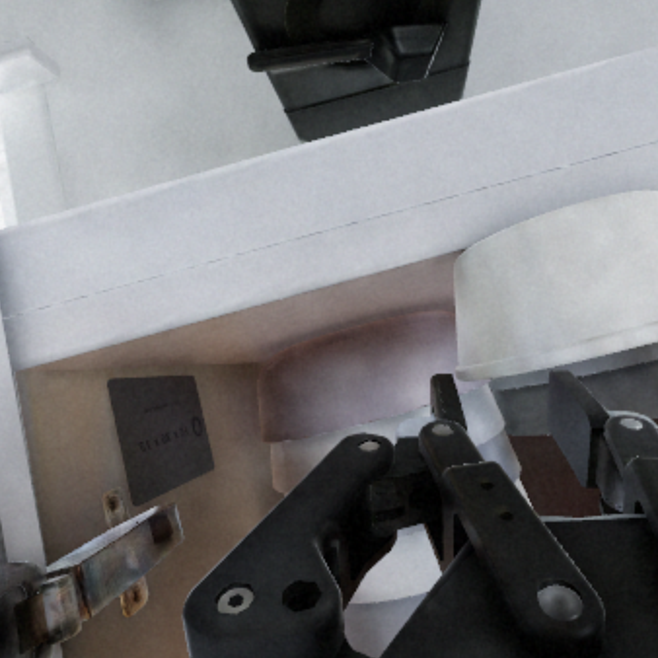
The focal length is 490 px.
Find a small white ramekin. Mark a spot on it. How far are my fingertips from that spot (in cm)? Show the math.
Where the fingertips would meet: at (499, 399), depth ≈ 17.0 cm
Small white ramekin: at (524, 296), depth ≈ 14.0 cm
Ahead = object depth − fingertip depth = 14.0 − 17.0 = -3.0 cm
Right of the fingertips ≈ 0.2 cm
Down from the fingertips ≈ -3.4 cm
Total distance = √(ahead² + right² + down²) = √((-3.0)² + 0.2² + (-3.4)²) = 4.5 cm
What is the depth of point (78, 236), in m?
0.176
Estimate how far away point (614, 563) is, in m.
0.083
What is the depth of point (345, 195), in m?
0.171
